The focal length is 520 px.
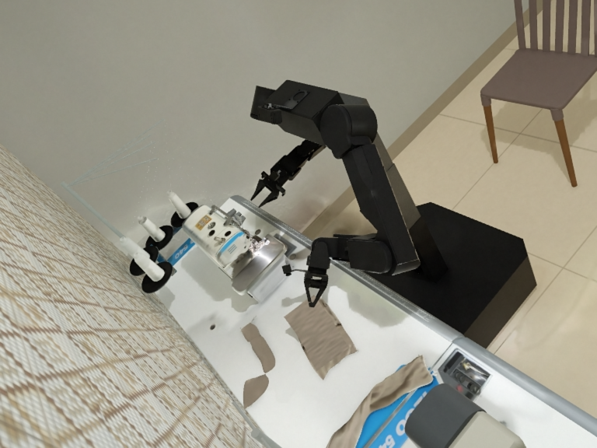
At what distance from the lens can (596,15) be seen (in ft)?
6.844

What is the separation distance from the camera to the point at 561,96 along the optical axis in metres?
2.152

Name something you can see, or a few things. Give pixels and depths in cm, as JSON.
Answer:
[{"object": "sewing machine component", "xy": [271, 257], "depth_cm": 171.0}, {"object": "taupe cloth", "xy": [415, 377], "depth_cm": 130.7}, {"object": "taupe fabric", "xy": [249, 337], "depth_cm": 166.4}, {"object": "chair", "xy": [540, 89], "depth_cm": 223.3}]

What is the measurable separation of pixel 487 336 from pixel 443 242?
1.415 ft

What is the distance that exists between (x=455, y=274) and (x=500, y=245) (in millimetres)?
218

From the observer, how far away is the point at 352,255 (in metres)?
1.393

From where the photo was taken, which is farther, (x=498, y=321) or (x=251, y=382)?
(x=498, y=321)

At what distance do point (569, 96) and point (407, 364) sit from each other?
4.748 feet

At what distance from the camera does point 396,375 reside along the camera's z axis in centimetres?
133.9

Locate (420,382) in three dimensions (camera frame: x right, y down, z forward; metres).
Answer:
(0.303, 0.395, 1.297)

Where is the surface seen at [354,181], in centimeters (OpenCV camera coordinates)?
(14.7, -11.1, 136.0)

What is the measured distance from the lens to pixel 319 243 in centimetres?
151.9

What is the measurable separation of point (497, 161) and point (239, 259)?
163.4 cm

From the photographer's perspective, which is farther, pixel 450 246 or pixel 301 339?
pixel 450 246

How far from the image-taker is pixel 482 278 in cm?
204.4

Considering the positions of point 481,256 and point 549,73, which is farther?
point 549,73

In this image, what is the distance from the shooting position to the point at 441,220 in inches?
91.71

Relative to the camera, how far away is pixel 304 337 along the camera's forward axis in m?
1.545
